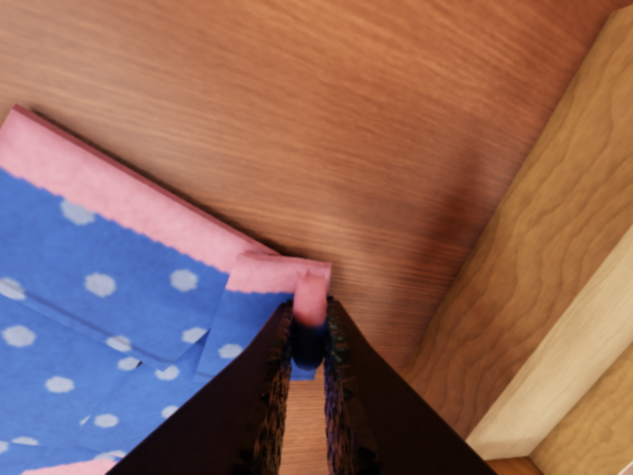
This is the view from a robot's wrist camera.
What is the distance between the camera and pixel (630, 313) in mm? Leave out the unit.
172
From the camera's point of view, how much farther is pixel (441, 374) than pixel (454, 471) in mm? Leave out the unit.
86
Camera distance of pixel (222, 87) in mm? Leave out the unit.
72
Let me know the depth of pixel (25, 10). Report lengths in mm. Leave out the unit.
57
